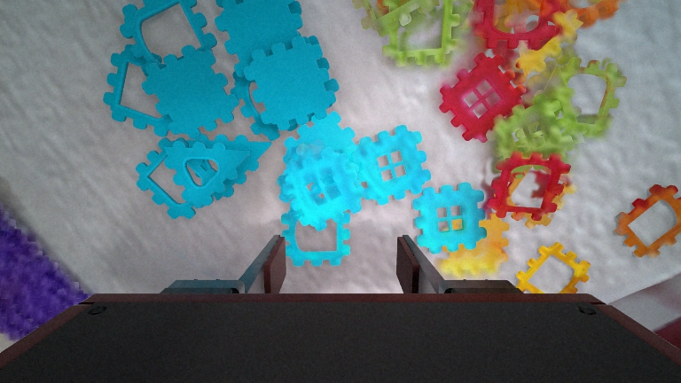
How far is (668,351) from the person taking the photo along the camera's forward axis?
77 mm

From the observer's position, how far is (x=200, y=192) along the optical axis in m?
0.249

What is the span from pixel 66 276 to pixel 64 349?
0.252 meters

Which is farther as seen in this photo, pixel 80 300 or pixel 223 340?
pixel 80 300

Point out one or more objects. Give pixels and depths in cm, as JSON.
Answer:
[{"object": "cyan triangle", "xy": [230, 162], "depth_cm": 24.1}, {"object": "cyan plate", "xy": [196, 79], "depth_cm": 22.8}, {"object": "cyan panel", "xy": [306, 152], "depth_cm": 24.6}, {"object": "yellow toothed toy", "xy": [534, 57], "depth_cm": 23.1}]

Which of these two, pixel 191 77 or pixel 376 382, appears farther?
pixel 191 77

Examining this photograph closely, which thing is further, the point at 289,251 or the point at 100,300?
the point at 289,251

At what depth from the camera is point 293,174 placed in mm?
246

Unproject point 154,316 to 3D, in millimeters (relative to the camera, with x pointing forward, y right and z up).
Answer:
(91, -52, -35)

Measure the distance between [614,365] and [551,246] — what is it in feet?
0.764

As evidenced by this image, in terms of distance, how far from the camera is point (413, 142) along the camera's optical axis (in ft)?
0.811

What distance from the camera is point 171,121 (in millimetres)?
242

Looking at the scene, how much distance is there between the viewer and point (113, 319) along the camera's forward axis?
0.090m

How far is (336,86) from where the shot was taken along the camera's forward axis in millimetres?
234

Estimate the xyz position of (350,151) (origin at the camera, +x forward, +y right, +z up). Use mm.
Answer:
(250, 8, 31)

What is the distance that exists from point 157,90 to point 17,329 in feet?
0.706

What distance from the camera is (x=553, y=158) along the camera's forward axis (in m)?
0.243

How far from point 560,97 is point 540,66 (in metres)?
0.028
